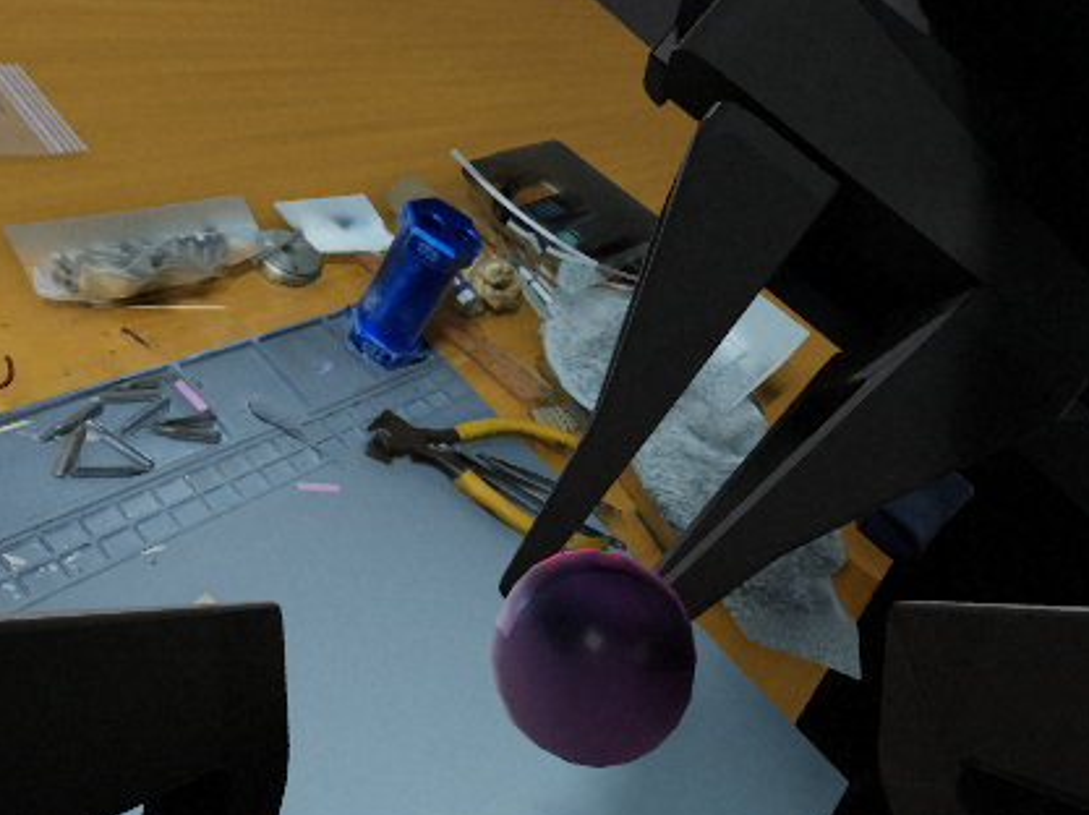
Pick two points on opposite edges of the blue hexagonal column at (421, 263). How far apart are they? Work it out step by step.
Physical size ≈ 8.6 cm
Edge pixels: (366, 360), (454, 206)
Apparent size = √((454 - 366)² + (360 - 206)²) = 177 px
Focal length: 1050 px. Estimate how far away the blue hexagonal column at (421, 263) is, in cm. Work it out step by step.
Depth = focal length × physical size / apparent size = 1050 × 8.6 / 177 = 51.0 cm
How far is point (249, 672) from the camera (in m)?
0.07
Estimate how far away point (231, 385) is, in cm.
45.8
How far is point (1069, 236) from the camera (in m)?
0.16
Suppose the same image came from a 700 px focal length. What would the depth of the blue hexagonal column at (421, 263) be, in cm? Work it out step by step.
Depth = focal length × physical size / apparent size = 700 × 8.6 / 177 = 34.0 cm
